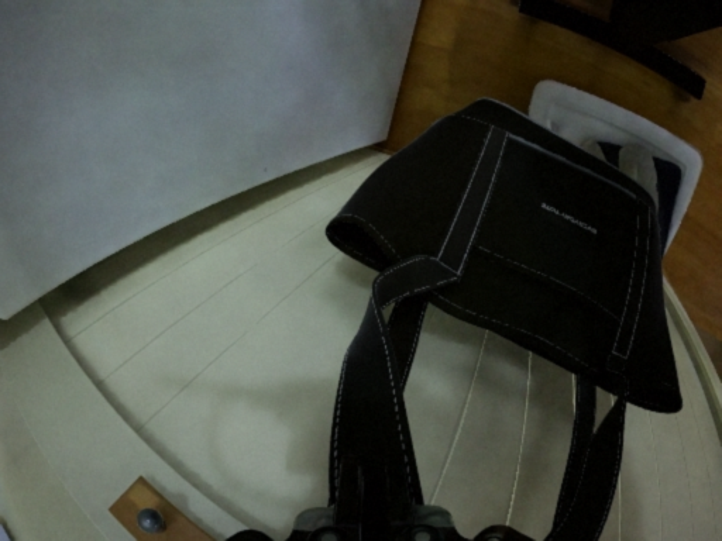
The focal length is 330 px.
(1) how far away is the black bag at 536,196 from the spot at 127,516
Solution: about 516 millimetres
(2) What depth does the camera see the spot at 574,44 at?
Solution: about 683 millimetres
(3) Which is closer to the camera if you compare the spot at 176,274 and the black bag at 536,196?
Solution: the black bag at 536,196
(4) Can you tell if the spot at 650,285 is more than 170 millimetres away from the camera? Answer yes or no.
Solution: yes
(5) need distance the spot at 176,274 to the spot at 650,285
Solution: about 646 millimetres
